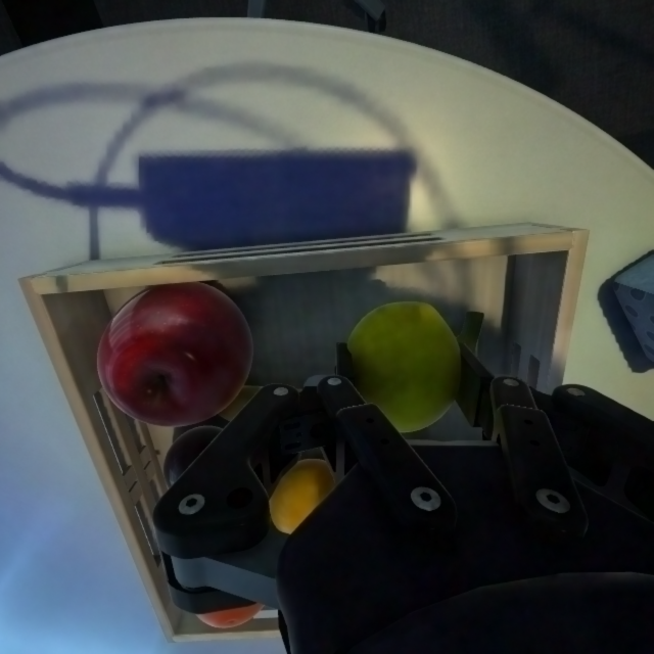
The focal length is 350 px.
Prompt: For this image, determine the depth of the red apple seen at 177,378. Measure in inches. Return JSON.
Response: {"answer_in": 6.5}

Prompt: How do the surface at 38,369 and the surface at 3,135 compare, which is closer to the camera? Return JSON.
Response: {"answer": "surface at 3,135"}

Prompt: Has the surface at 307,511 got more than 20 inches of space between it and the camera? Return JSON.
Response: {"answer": false}

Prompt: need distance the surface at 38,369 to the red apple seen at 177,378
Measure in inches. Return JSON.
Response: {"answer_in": 6.3}

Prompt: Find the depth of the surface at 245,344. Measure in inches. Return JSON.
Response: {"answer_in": 7.4}

